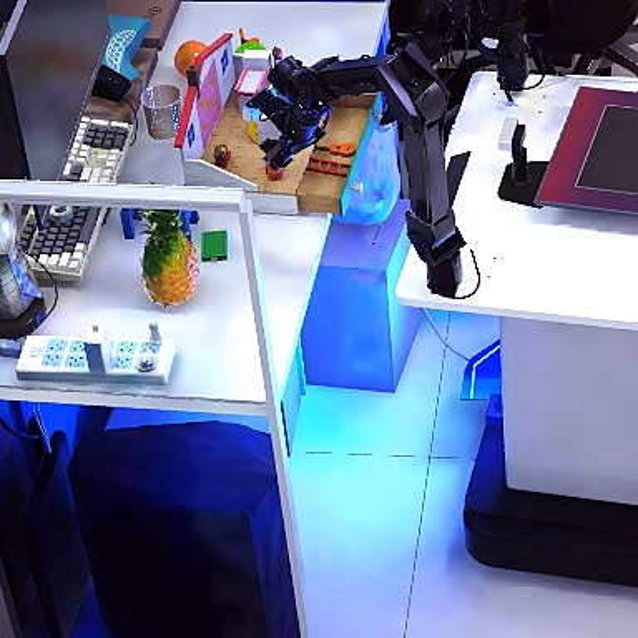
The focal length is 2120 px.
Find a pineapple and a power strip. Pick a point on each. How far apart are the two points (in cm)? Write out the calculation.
Pineapple: pixel (161, 283), depth: about 367.6 cm
Power strip: pixel (87, 366), depth: about 358.6 cm
Offset across the image: about 18.8 cm
Depth offset = 367.6 - 358.6 = 9.0 cm
Straight-line distance = sqrt(offset across the image^2 + depth offset^2) = sqrt(18.8^2 + 9.0^2) = 20.8 cm
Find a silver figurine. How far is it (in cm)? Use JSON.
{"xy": [9, 313], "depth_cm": 368.8}
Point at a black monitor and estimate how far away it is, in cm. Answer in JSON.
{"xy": [62, 62], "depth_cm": 375.9}
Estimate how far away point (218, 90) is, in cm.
401.7
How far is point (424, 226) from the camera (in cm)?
355.6
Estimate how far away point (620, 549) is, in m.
3.99
